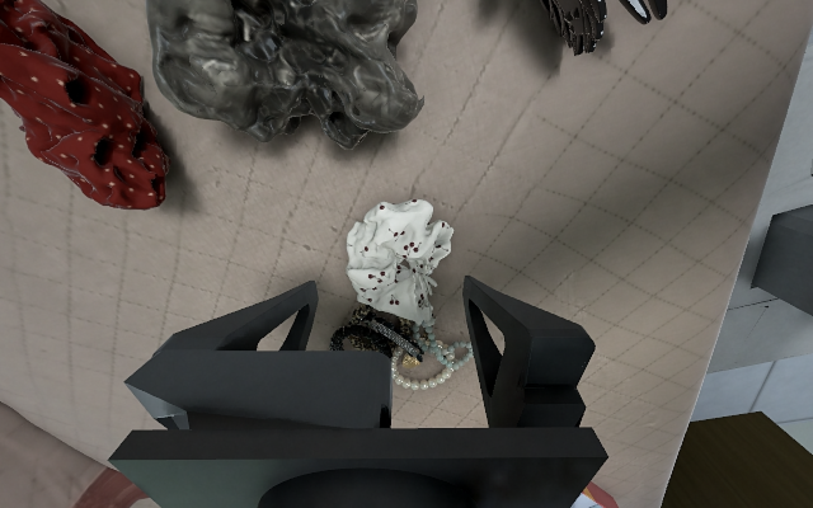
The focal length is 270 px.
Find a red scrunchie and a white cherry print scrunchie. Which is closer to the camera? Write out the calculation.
Red scrunchie: at (120, 156), depth: about 12.7 cm
White cherry print scrunchie: at (380, 264), depth: about 18.7 cm
Compare the depths: 12.7 < 18.7
Closer: red scrunchie
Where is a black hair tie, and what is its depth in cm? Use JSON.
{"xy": [335, 339], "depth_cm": 23.1}
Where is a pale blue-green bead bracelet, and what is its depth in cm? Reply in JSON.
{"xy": [432, 351], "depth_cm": 23.4}
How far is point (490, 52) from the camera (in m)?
0.145
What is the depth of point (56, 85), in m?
0.103
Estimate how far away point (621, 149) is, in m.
0.165
